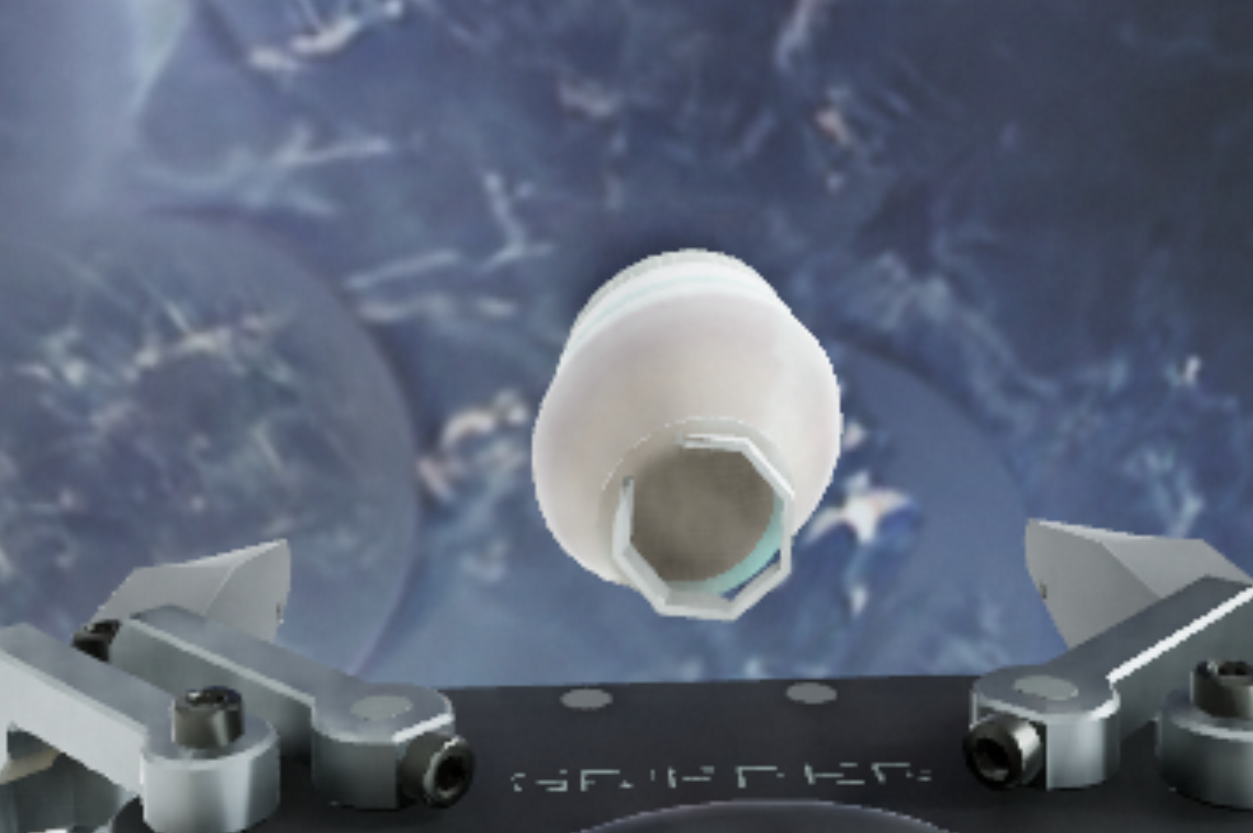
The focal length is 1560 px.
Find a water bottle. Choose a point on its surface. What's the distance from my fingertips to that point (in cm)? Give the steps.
Where the fingertips would meet: pixel (648, 527), depth: about 23.5 cm
Water bottle: pixel (673, 428), depth: about 26.0 cm
Ahead = object depth - fingertip depth = 26.0 - 23.5 = 2.5 cm
Right of the fingertips: about 0.6 cm
Down from the fingertips: about -1.2 cm
Total distance = sqrt(ahead^2 + right^2 + down^2) = sqrt(2.5^2 + 0.6^2 + (-1.2)^2) = 2.8 cm
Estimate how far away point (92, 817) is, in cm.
15.3
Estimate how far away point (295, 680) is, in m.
0.128
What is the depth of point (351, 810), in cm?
11.9
